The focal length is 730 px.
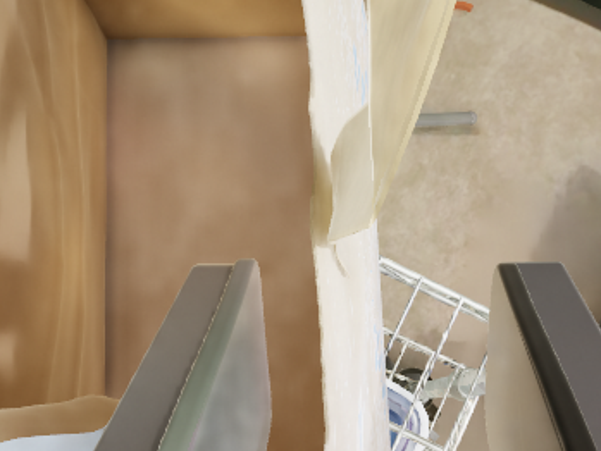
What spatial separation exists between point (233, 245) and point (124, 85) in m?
0.133

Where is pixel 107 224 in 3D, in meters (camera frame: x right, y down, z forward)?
(-0.122, 0.000, 0.484)

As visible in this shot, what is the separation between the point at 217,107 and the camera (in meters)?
0.501

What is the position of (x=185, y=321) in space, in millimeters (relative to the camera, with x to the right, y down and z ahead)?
(-10, 9, 67)

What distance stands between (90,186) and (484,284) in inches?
44.53

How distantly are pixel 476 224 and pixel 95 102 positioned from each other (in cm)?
112.3

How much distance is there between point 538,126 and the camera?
152.8 centimetres

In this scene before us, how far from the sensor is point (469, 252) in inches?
57.83

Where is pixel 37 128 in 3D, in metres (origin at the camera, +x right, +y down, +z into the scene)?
(-0.098, -0.036, 0.287)

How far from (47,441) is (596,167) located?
159.3 centimetres

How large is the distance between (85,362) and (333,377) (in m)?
0.305

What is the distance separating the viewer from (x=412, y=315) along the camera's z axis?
56.81 inches

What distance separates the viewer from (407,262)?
146.9cm

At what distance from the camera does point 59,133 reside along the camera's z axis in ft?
1.125

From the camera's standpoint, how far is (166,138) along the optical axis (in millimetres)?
497

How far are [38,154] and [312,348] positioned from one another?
9.08 inches

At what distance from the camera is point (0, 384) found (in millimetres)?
243

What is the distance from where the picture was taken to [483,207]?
4.889 ft
